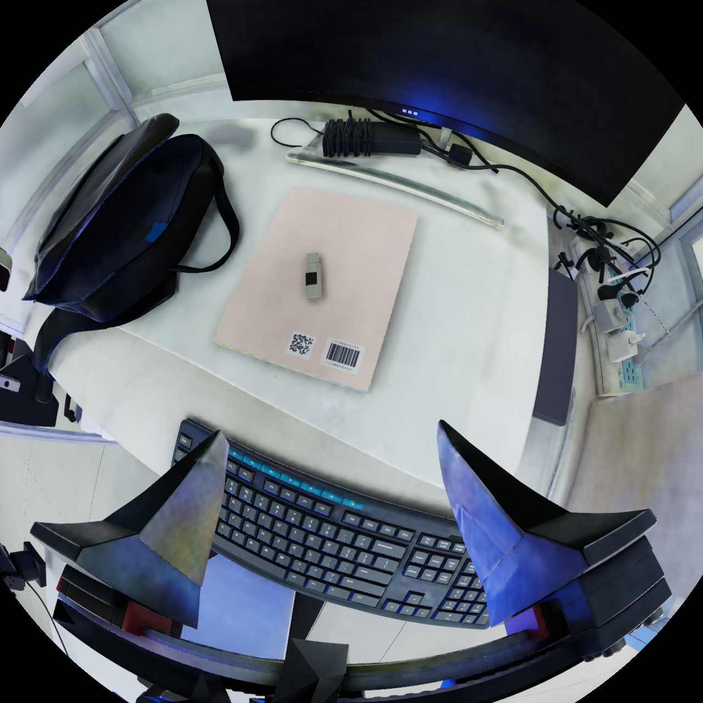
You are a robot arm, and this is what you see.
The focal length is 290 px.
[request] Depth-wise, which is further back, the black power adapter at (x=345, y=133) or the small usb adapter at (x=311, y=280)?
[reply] the black power adapter
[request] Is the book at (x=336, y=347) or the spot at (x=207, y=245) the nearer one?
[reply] the book at (x=336, y=347)
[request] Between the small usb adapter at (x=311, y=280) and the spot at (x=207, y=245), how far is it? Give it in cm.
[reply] 16.4 centimeters
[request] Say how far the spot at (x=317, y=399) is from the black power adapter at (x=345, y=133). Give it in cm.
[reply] 34.5 centimeters
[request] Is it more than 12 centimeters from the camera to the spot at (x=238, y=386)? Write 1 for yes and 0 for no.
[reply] 1
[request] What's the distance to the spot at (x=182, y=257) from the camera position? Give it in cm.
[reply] 27.3 centimeters
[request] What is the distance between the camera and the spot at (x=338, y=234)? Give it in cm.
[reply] 28.8 centimeters
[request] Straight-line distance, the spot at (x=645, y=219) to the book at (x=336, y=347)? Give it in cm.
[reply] 55.8 centimeters
